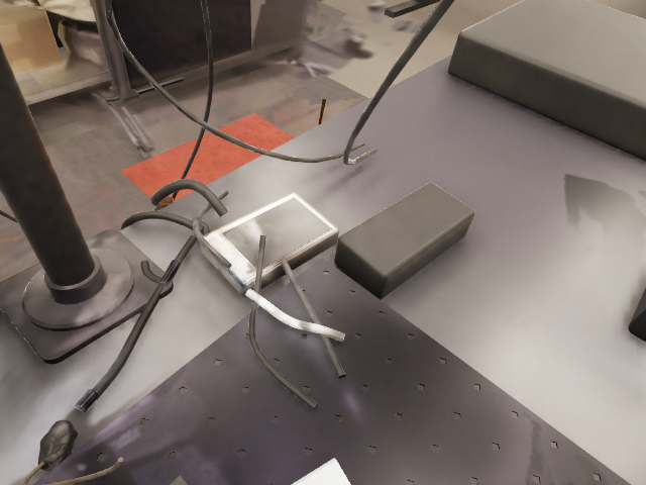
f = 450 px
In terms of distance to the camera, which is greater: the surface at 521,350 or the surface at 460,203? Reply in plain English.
The surface at 460,203, by depth.
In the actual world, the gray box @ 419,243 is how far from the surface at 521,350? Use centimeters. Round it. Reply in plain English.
roughly 10 cm
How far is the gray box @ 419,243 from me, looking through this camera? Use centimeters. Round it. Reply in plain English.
Looks like 34 cm.
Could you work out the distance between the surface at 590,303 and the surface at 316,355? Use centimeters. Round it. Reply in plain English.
Somewhere around 23 cm.
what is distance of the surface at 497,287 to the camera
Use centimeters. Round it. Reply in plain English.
36 cm.
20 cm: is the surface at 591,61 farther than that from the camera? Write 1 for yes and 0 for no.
1
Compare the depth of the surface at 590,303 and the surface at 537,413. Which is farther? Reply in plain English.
It's the surface at 590,303.
